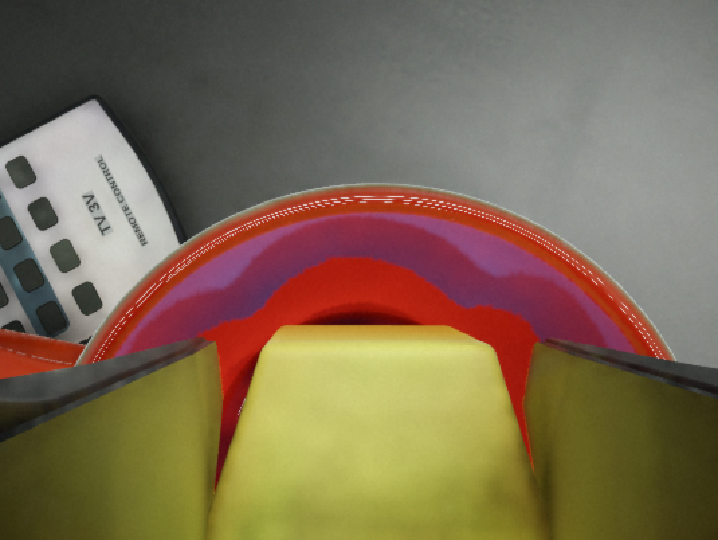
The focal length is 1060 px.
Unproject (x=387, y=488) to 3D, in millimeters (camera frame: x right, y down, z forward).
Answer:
(3, 24, 118)

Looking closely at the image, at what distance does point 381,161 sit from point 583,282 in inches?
4.66

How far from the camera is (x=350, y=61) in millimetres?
256

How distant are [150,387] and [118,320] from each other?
0.056 metres

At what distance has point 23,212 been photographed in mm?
230

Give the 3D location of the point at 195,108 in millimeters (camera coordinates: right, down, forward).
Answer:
(-39, -39, 254)

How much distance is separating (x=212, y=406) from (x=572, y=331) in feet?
0.199

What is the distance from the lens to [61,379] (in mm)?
76

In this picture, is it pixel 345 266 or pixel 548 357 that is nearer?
pixel 548 357

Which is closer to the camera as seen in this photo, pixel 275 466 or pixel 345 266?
pixel 275 466

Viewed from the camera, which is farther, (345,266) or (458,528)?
(345,266)

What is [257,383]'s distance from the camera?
0.385ft

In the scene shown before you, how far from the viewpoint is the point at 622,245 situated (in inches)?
9.97

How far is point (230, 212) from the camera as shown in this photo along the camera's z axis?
252 mm

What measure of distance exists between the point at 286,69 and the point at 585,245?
0.272 feet

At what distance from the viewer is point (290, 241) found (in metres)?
0.150

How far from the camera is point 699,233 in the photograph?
10.00 inches
